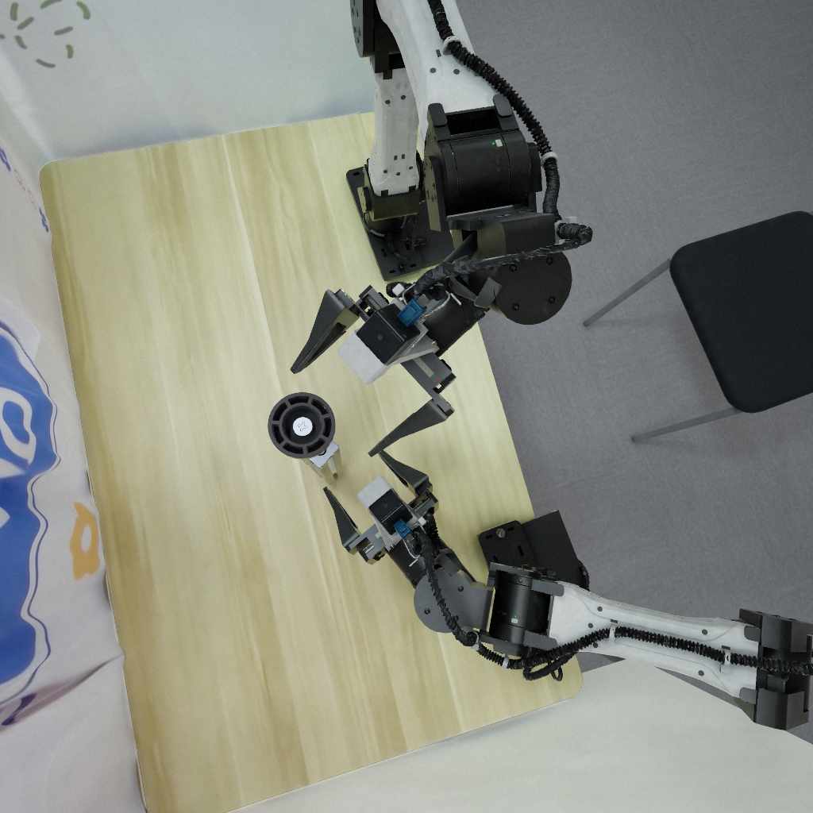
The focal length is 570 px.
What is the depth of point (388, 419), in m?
0.889
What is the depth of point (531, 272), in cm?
38.2
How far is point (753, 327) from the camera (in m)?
1.291
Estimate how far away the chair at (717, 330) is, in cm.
130.7
